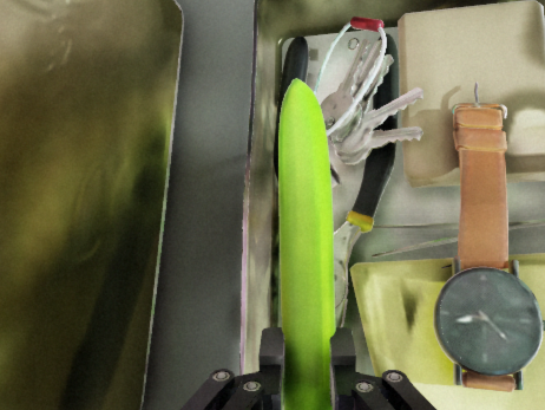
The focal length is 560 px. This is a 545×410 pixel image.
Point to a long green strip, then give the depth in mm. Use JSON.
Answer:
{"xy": [295, 121], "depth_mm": 201}

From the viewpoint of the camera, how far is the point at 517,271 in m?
0.223

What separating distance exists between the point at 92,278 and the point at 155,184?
67 millimetres

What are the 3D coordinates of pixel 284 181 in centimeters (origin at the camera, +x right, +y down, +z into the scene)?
(0.4, -0.8, 19.7)

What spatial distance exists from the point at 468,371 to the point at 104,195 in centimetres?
17.1

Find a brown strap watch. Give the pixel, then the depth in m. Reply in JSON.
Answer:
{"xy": [483, 300], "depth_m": 0.218}

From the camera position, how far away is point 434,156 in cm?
25.0

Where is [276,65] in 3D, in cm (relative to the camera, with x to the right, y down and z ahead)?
(0.2, -7.6, 30.6)

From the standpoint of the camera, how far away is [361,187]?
27.0 cm

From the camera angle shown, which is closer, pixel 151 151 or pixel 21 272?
pixel 21 272

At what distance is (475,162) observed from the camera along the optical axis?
9.15 inches

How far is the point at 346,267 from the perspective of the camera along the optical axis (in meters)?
0.266

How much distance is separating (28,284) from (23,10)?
0.101 m

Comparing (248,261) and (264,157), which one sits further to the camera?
(264,157)

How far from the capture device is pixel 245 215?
0.243 meters

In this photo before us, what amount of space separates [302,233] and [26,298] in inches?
4.12

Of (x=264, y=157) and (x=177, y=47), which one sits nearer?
(x=264, y=157)

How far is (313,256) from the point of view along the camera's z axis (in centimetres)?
18.9

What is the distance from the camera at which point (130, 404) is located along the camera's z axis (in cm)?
27.2
